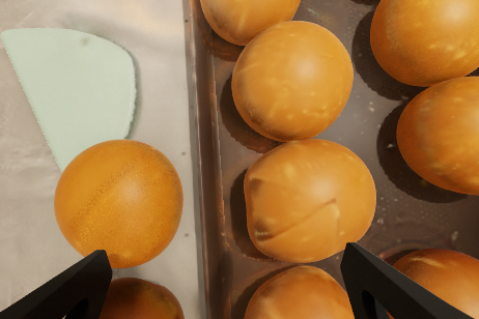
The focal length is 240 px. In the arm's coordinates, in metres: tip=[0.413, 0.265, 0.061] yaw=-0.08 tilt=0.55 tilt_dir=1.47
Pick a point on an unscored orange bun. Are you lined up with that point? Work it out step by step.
Unscored orange bun: pixel (112, 201)
Spot straight below the gripper: (228, 211)
Gap right in the picture ≈ -0.076 m
Gap up in the picture ≈ 0.016 m
Picture right, in the arm's axes = (cos(yaw), sin(yaw)) = (cos(-0.08), sin(-0.08)) = (0.997, -0.080)
Picture up, in the arm's axes = (-sin(yaw), cos(yaw)) = (0.080, 0.997)
Move = gap right × picture right + gap up × picture up = -0.076 × (0.997, -0.080) + 0.016 × (0.080, 0.997) = (-0.074, 0.022) m
Goal = tip + move = (0.413, 0.265) + (-0.074, 0.022) = (0.339, 0.287) m
Distance to move = √((-0.074)² + 0.022²) = 0.077 m
Lined up (within 0.02 m)? 0.077 ≥ 0.02, so no
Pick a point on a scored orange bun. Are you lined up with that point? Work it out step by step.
Scored orange bun: pixel (289, 198)
Spot straight below the gripper: (228, 211)
Gap right in the picture ≈ 0.041 m
Gap up in the picture ≈ 0.017 m
Picture right, in the arm's axes = (cos(yaw), sin(yaw)) = (cos(-0.08), sin(-0.08)) = (0.997, -0.080)
Picture up, in the arm's axes = (-sin(yaw), cos(yaw)) = (0.080, 0.997)
Move = gap right × picture right + gap up × picture up = 0.041 × (0.997, -0.080) + 0.017 × (0.080, 0.997) = (0.042, 0.014) m
Goal = tip + move = (0.413, 0.265) + (0.042, 0.014) = (0.455, 0.279) m
Distance to move = √(0.042² + 0.014²) = 0.044 m
Lined up (within 0.02 m)? 0.044 ≥ 0.02, so no
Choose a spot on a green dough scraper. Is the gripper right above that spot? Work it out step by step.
Green dough scraper: pixel (84, 110)
Spot straight below the gripper: (228, 211)
Gap right in the picture ≈ -0.137 m
Gap up in the picture ≈ 0.095 m
Picture right, in the arm's axes = (cos(yaw), sin(yaw)) = (cos(-0.08), sin(-0.08)) = (0.997, -0.080)
Picture up, in the arm's axes = (-sin(yaw), cos(yaw)) = (0.080, 0.997)
Move = gap right × picture right + gap up × picture up = -0.137 × (0.997, -0.080) + 0.095 × (0.080, 0.997) = (-0.129, 0.106) m
Goal = tip + move = (0.413, 0.265) + (-0.129, 0.106) = (0.284, 0.371) m
Distance to move = √((-0.129)² + 0.106²) = 0.167 m
Lined up (within 0.02 m)? 0.167 ≥ 0.02, so no
